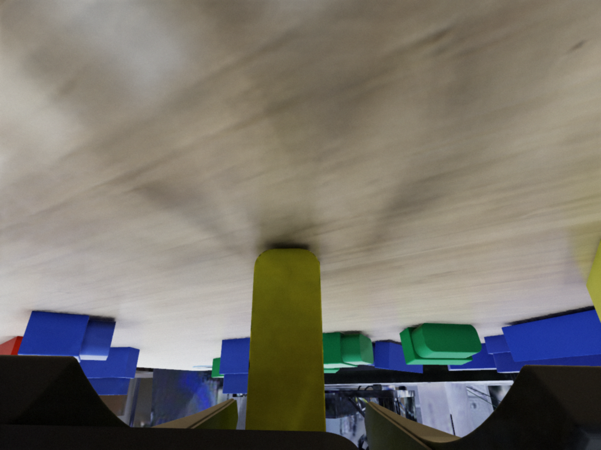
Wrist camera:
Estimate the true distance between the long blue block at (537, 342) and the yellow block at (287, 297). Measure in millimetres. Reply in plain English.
They're about 277 mm apart.

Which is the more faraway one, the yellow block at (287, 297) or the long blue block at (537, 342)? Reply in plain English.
The long blue block, I'd say.

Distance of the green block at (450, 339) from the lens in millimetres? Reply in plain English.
318 mm from the camera.

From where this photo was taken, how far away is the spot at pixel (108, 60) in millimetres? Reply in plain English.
Around 66 mm.

